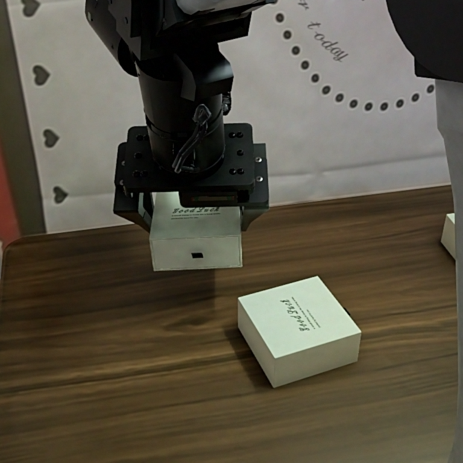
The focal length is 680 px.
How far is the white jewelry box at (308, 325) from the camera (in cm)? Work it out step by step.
Actual size ≈ 8.9 cm
Opposite edges: (249, 345), (349, 313)
Size in the image = sqrt((349 - 249)^2 + (345 - 313)^2) = 105 px
Distance from the camera = focal length * actual size / size in the image = 680 * 8.9 / 105 = 57.6 cm
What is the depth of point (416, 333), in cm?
60.3
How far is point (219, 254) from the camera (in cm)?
58.6
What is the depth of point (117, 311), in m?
0.63
